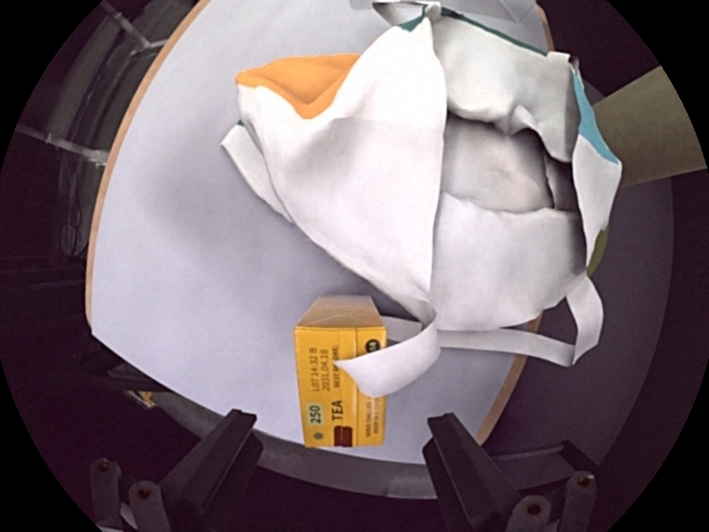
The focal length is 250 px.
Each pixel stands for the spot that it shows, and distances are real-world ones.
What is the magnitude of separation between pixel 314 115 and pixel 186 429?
1438mm

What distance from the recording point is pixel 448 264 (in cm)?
16.1

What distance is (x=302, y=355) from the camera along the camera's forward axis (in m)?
0.10

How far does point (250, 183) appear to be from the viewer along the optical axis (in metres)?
0.20

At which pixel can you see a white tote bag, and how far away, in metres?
(451, 125), 0.195 metres

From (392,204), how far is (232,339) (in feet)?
0.60

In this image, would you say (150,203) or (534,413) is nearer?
(150,203)

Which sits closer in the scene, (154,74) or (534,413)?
(154,74)

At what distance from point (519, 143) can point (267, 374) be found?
13.06 inches

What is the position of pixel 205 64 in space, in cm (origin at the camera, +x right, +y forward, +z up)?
(-17.5, 19.2, 23.7)

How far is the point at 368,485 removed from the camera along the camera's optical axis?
897 mm

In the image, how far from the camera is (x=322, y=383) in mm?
100

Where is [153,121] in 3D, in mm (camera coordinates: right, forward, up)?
(-236, 194, 169)

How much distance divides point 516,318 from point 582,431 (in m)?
1.88

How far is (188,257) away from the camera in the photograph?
20.3 cm

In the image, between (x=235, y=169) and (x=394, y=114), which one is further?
(x=235, y=169)

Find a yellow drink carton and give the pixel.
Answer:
[331, 407]

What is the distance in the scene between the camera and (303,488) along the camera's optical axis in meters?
0.84

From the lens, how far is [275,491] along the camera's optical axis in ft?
2.52
